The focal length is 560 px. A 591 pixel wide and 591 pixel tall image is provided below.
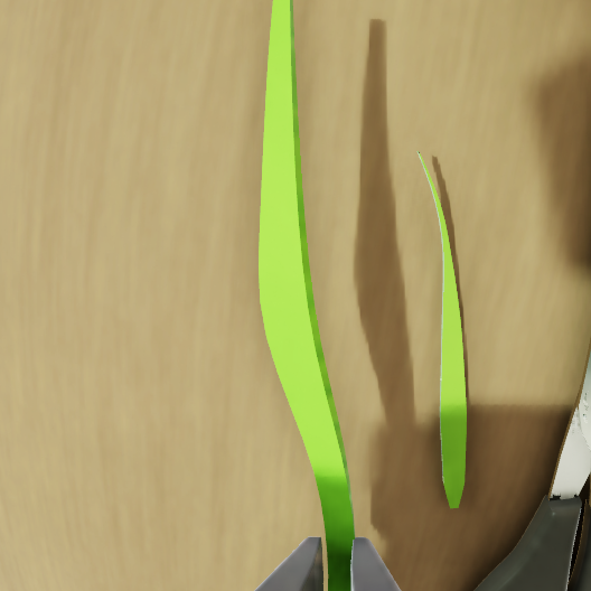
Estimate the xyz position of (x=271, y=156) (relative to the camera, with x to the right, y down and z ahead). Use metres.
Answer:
(-0.004, -0.021, 0.084)

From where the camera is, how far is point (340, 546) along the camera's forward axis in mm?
100

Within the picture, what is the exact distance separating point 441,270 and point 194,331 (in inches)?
2.19

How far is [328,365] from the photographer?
0.12 metres

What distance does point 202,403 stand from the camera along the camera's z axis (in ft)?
0.42

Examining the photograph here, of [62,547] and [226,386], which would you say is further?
[62,547]

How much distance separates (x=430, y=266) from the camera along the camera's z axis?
0.11 m

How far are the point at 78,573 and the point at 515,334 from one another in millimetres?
143

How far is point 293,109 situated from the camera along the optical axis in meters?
0.08

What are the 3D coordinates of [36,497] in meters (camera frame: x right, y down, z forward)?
(-0.077, 0.055, 0.144)

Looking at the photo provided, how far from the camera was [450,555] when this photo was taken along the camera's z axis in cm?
13.0

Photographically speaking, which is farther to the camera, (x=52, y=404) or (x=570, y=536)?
(x=52, y=404)

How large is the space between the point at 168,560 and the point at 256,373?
65mm

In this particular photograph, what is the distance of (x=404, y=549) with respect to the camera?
131 mm

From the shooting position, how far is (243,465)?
0.13m

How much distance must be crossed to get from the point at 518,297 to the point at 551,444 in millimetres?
38

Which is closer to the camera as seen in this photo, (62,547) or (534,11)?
(534,11)
